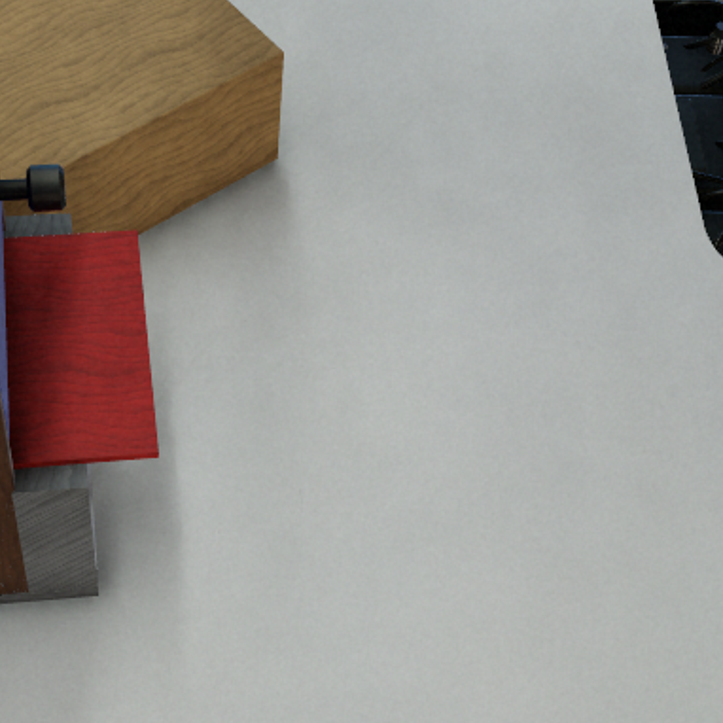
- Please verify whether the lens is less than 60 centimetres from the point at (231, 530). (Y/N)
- N.
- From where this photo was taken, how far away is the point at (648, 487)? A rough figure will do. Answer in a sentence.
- The range from the camera to the point at (648, 487) is 82 centimetres.
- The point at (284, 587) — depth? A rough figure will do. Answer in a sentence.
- The point at (284, 587) has a depth from the camera of 77 centimetres.
